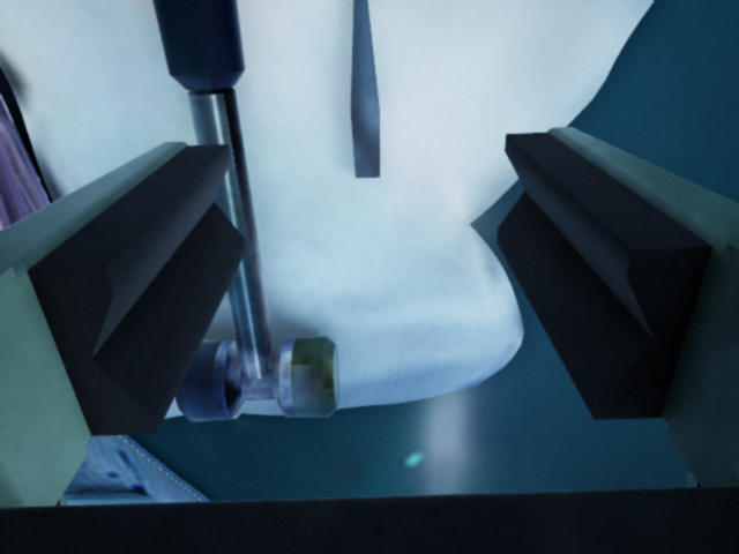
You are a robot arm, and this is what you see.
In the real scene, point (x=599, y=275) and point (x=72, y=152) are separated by 6.5in, point to point.
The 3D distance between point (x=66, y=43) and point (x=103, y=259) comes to 5.4in.
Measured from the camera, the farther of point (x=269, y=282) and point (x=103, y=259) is point (x=269, y=282).
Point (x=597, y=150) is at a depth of 3.0in.
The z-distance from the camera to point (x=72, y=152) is 6.5in.
